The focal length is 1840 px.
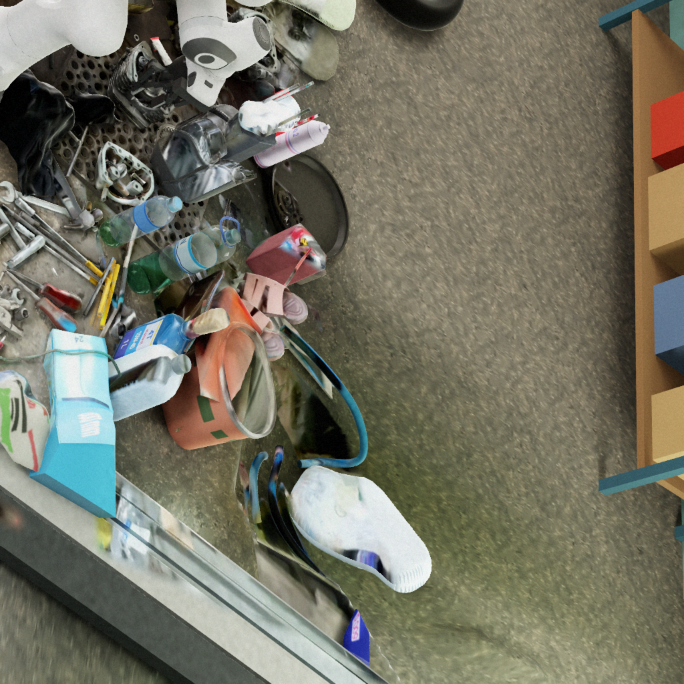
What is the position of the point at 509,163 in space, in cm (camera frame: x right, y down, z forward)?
(47.7, -50.5, 522.5)

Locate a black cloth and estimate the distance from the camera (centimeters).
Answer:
(30, 110), 369.3 centimeters

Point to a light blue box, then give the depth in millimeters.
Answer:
(79, 441), 3421 millimeters

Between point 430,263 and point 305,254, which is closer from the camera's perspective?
point 305,254

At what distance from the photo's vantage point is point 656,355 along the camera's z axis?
5.241m

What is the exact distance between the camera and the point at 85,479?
3445mm

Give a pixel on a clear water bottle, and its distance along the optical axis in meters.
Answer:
(143, 224), 3.800 meters

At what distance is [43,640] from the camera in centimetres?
345.5

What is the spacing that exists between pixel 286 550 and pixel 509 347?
1.104 metres

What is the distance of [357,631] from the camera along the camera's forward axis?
4111 millimetres

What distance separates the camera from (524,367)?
4.977 meters

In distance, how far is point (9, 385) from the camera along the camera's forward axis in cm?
341.9

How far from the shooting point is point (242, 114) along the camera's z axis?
3900 mm

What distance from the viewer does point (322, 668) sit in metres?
3.894

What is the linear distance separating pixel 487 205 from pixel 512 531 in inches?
36.74

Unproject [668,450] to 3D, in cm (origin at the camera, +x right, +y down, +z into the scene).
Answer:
(89.2, 29.7, 503.4)

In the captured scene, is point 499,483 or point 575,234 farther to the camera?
point 575,234

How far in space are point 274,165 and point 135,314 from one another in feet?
2.231

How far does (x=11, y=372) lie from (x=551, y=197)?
2304 millimetres

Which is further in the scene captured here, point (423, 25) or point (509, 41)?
point (509, 41)
